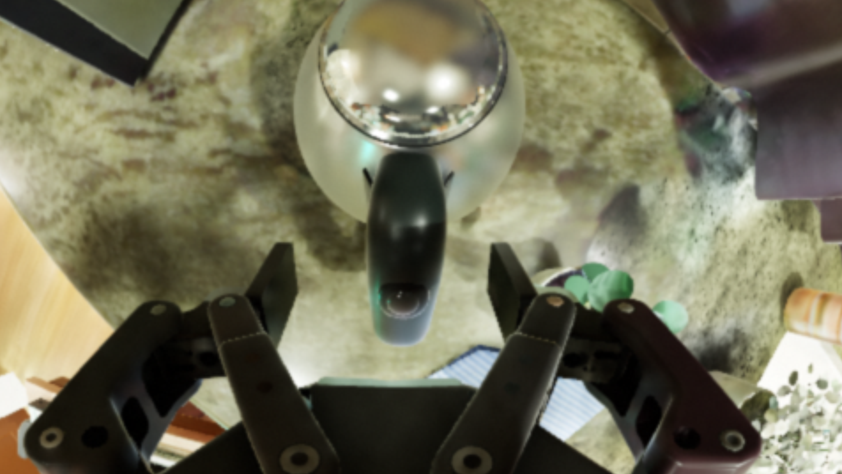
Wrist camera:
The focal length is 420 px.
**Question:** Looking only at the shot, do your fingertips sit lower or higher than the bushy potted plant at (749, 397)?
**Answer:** The fingertips are higher in the shot.

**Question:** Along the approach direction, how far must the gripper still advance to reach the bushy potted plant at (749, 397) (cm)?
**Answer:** Around 5.9 centimetres forward.

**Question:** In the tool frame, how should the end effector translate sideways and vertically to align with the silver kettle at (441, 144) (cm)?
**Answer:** The sideways and vertical offset from the gripper's axis to the silver kettle at (441, 144) is 2.0 centimetres to the right and 3.7 centimetres up.

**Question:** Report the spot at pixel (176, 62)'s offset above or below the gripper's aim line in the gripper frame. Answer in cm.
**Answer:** The up/down offset of the spot at pixel (176, 62) from the tool axis, in the gripper's frame, is 7.7 centimetres up.

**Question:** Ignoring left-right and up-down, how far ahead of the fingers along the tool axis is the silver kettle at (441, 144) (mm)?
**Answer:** 28 millimetres along the approach axis.

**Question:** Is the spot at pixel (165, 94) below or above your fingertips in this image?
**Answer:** The spot at pixel (165, 94) appears above the fingertips in the image.

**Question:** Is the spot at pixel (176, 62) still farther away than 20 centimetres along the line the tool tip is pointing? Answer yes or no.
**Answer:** Yes

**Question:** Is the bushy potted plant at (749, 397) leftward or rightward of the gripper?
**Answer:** The answer is right.

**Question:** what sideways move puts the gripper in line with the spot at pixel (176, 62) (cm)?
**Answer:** For the spot at pixel (176, 62): 23.7 centimetres to the left.

